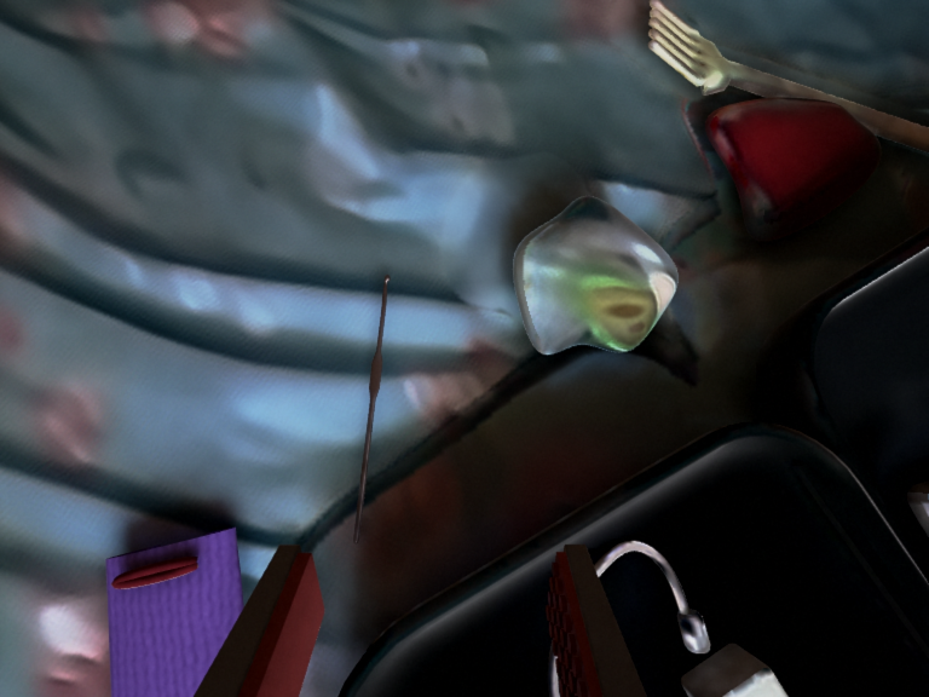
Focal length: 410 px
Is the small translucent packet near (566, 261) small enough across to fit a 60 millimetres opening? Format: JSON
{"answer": false}
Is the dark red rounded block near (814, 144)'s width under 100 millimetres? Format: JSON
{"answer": true}
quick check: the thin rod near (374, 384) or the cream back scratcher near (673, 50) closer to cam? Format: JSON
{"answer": "thin rod"}
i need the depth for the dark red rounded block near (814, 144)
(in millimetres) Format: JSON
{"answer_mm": 232}
